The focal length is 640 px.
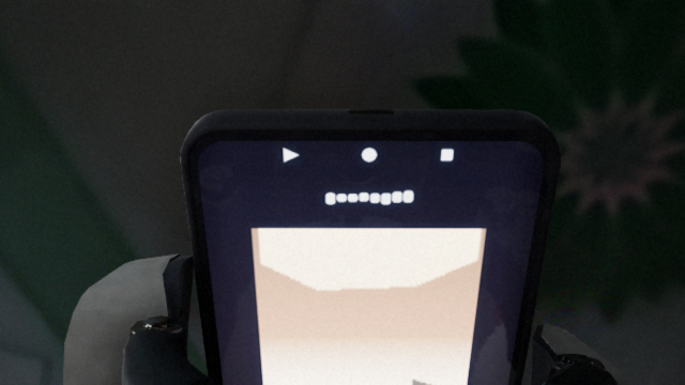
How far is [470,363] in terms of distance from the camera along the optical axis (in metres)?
0.152

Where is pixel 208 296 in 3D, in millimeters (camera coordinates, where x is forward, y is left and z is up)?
(144, 30, -23)

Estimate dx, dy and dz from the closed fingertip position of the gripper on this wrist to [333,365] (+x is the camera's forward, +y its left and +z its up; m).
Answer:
(-0.015, 0.007, -0.002)

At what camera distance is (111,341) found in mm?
114

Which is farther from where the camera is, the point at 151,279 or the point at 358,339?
the point at 358,339

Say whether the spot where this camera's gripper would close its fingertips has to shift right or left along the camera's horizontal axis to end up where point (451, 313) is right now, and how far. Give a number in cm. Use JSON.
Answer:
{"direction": "right", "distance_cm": 2.0}

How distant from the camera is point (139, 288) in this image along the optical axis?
0.120 metres

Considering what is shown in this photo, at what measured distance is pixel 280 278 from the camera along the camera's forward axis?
5.55 inches

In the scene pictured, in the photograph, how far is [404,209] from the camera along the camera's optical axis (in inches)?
5.22

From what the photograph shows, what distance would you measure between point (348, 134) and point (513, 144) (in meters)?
0.032

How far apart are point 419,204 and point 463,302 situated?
2.8 centimetres

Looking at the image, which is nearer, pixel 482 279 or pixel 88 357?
pixel 88 357

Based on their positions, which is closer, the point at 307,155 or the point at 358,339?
the point at 307,155

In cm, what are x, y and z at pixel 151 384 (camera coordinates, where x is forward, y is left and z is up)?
(8.7, 2.6, -2.6)

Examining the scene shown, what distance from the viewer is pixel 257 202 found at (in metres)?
0.132

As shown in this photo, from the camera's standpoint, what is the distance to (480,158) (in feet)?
0.418

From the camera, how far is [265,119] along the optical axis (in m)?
0.125

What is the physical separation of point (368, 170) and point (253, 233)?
28 mm

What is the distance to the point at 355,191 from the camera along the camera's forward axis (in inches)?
5.15

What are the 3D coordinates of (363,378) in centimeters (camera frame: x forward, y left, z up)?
(15.5, -0.5, -4.5)

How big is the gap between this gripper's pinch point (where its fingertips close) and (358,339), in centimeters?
1.9
